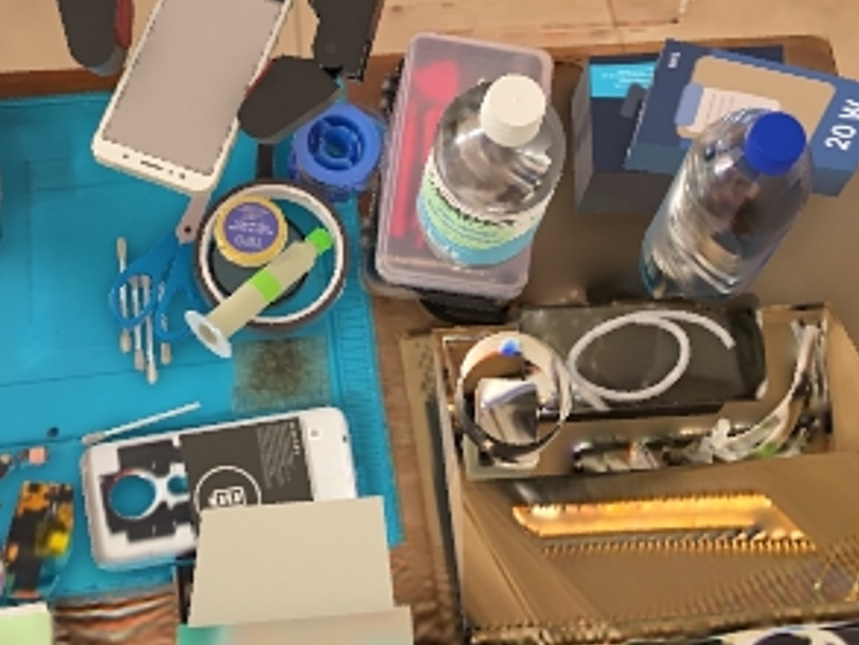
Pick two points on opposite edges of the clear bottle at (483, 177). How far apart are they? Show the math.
Actual size ~ 7.0 cm
Edges: (428, 160), (550, 199)
Size in the image = sqrt((550 - 428)**2 + (199 - 160)**2) = 128 px
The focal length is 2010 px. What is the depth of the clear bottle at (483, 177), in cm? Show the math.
Distance = focal length * actual size / size in the image = 2010 * 7.0 / 128 = 109.9 cm
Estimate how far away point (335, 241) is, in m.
1.21
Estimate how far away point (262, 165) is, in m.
1.24
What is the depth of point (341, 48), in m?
1.08
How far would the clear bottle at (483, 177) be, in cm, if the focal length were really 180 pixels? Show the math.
Distance = focal length * actual size / size in the image = 180 * 7.0 / 128 = 9.8 cm
